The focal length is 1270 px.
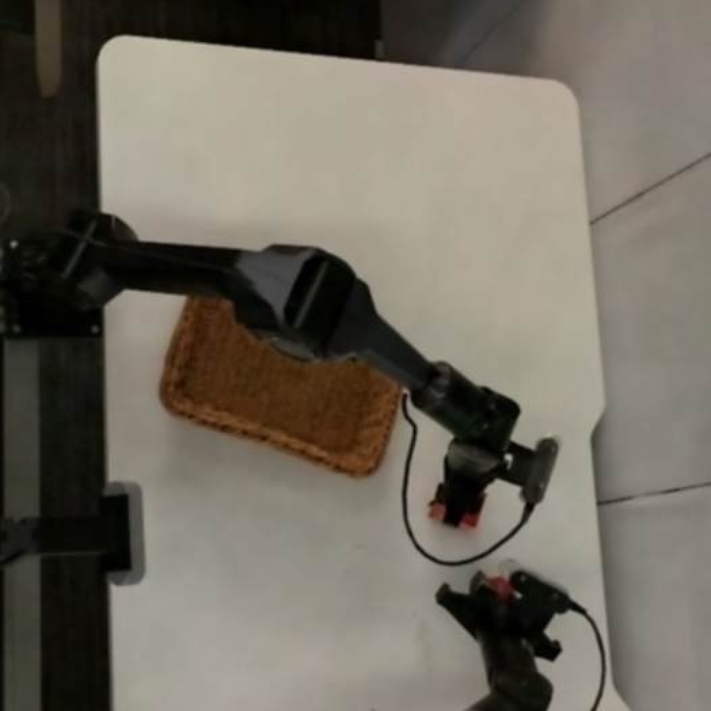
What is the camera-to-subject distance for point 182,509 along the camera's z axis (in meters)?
1.556

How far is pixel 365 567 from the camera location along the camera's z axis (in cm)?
162.2

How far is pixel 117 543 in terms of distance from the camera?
1.088m

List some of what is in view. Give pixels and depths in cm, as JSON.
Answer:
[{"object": "brown wicker basket", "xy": [350, 462], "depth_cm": 159.5}]

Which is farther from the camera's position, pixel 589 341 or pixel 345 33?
pixel 345 33

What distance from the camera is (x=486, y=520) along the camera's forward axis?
169.3 cm

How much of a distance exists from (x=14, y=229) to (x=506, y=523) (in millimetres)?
1112

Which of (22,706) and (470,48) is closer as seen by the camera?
(22,706)

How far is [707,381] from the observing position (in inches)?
61.91

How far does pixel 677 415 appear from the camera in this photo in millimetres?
1631

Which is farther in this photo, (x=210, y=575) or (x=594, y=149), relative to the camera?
(x=594, y=149)

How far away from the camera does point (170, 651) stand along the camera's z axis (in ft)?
4.980

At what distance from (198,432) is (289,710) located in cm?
35.8

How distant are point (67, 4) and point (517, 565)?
1.540m

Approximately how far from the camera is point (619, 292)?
69.41 inches

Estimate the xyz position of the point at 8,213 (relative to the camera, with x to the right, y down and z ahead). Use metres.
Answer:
(-0.623, -0.255, 2.311)

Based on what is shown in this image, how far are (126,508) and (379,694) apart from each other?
2.059 feet

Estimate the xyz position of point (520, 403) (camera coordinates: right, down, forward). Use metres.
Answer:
(0.227, 0.066, 1.745)
